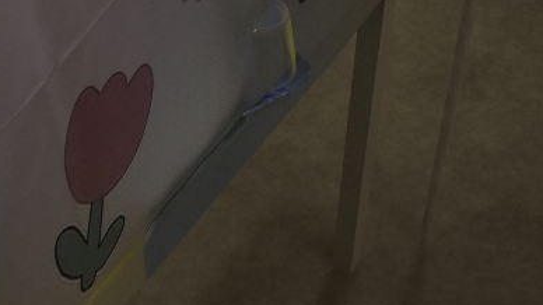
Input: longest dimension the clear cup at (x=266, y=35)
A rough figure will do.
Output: ~10 cm.
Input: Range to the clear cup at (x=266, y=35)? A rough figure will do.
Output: ~123 cm.
